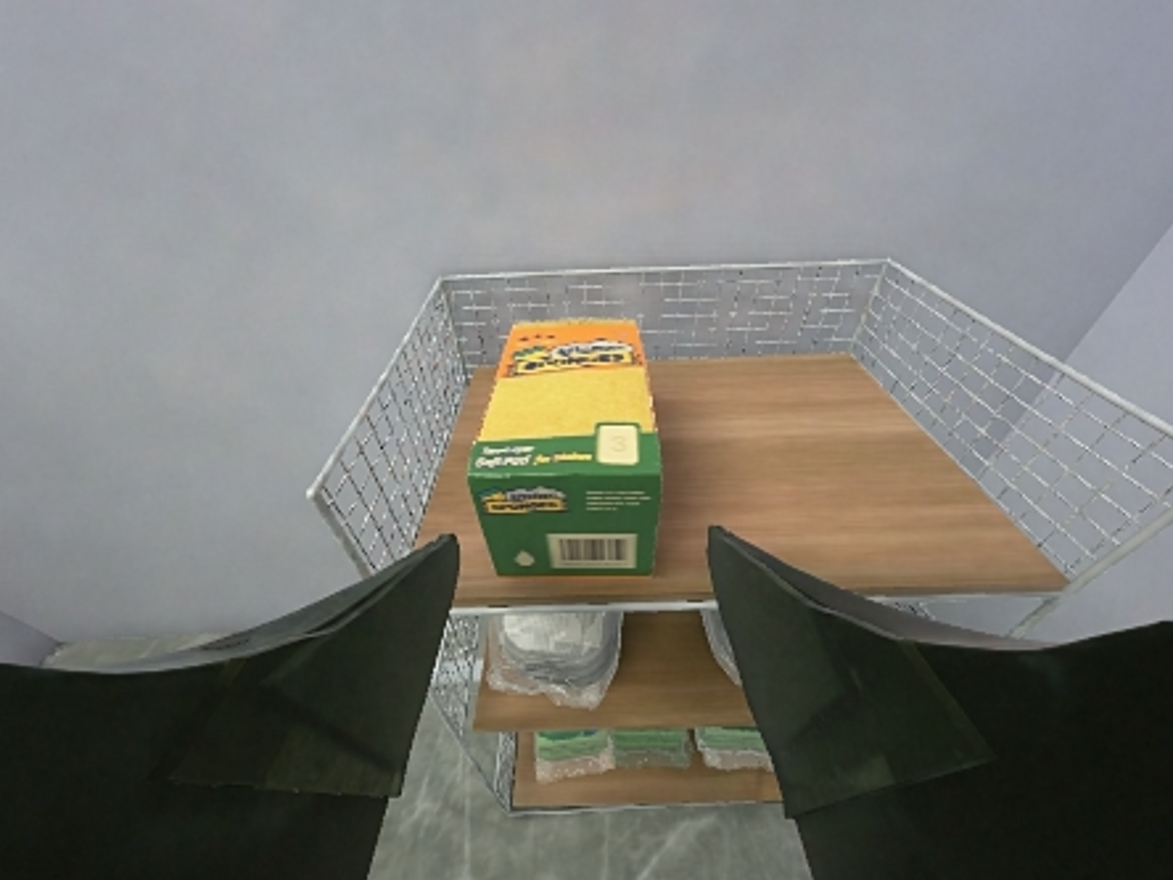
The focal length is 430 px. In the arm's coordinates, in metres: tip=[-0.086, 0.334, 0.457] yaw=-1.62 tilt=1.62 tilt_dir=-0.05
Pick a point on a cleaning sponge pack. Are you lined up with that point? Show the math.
Cleaning sponge pack: pixel (548, 500)
Going straight down, the gripper lands at: (599, 809)
Gap right in the picture: about -0.012 m
Gap up in the picture: about 0.017 m
Picture right, in the arm's axes = (cos(yaw), sin(yaw)) = (cos(-1.62), sin(-1.62)) = (-0.049, -0.999)
Picture up, in the arm's axes = (-sin(yaw), cos(yaw)) = (0.999, -0.049)
Move = gap right * picture right + gap up * picture up = -0.012 * (-0.049, -0.999) + 0.017 * (0.999, -0.049) = (0.018, 0.011) m
Target = tip + move = (-0.086, 0.334) + (0.018, 0.011) = (-0.068, 0.345) m
Length of the move = sqrt(0.018^2 + 0.011^2) = 0.021 m
Lined up (within 0.02 m)? 0.021 >= 0.02, so no
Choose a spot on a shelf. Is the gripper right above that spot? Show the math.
Shelf: pixel (846, 492)
Going straight down, the gripper lands at: (599, 809)
Gap right in the picture: about 0.136 m
Gap up in the picture: about 0.062 m
Picture right, in the arm's axes = (cos(yaw), sin(yaw)) = (cos(-1.62), sin(-1.62)) = (-0.049, -0.999)
Picture up, in the arm's axes = (-sin(yaw), cos(yaw)) = (0.999, -0.049)
Move = gap right * picture right + gap up * picture up = 0.136 * (-0.049, -0.999) + 0.062 * (0.999, -0.049) = (0.055, -0.139) m
Target = tip + move = (-0.086, 0.334) + (0.055, -0.139) = (-0.031, 0.195) m
Length of the move = sqrt(0.055^2 + (-0.139)^2) = 0.149 m
Lined up (within 0.02 m)? 0.149 >= 0.02, so no
